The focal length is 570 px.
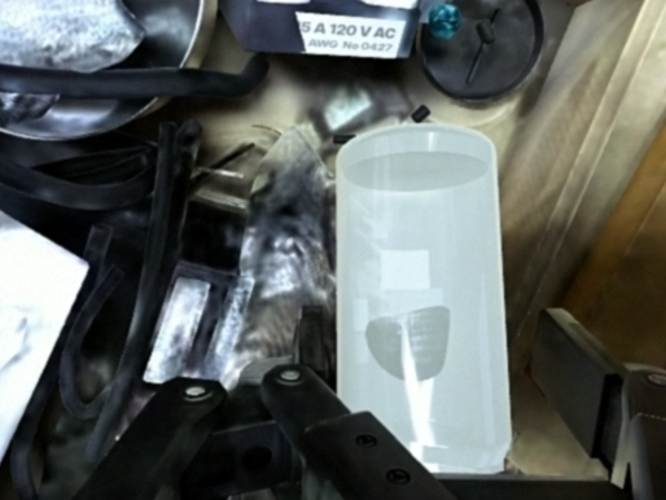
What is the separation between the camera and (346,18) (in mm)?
137

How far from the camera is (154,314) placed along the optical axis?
167mm

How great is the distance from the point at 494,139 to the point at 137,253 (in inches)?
4.93

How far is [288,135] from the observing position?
170 millimetres

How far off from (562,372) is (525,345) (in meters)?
0.074

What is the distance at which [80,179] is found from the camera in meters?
0.158

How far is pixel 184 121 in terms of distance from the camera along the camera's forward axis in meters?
0.185

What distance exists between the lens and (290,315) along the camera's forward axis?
17.3 cm

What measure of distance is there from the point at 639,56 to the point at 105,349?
0.187 m

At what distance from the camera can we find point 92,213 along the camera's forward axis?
0.187m

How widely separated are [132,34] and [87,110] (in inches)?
1.36

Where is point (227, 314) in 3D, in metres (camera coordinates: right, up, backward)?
(-0.031, -0.018, -0.164)

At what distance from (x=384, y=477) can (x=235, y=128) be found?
5.25 inches

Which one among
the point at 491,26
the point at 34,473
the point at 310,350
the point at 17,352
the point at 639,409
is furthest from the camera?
the point at 34,473

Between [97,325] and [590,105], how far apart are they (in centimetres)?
17.1

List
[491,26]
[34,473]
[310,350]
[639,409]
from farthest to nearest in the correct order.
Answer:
[34,473] > [491,26] > [310,350] > [639,409]

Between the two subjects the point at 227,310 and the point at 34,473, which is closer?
the point at 227,310

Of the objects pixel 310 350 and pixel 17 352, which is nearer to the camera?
pixel 310 350

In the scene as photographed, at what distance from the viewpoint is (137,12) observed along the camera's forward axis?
0.154 meters

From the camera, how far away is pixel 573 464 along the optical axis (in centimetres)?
23.6

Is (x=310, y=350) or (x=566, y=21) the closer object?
(x=310, y=350)

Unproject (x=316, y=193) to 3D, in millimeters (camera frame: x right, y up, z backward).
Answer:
(-5, 18, -179)

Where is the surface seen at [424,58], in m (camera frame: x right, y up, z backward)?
(0.028, 0.059, -0.176)
